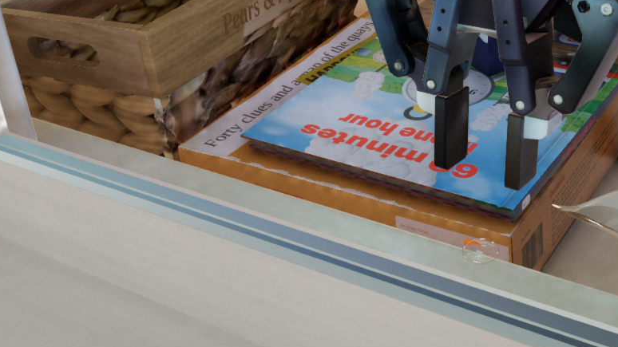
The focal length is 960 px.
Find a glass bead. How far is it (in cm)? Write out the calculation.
Pixel: (490, 250)
Endpoints: (462, 250), (498, 250)
Size in the image = 498 - 462 = 36 px
True size: about 1.8 cm
Depth = focal length * true size / size in the image = 960 * 1.8 / 36 = 48.0 cm
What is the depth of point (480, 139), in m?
0.61
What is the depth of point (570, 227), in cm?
62.1
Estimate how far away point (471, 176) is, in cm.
57.1
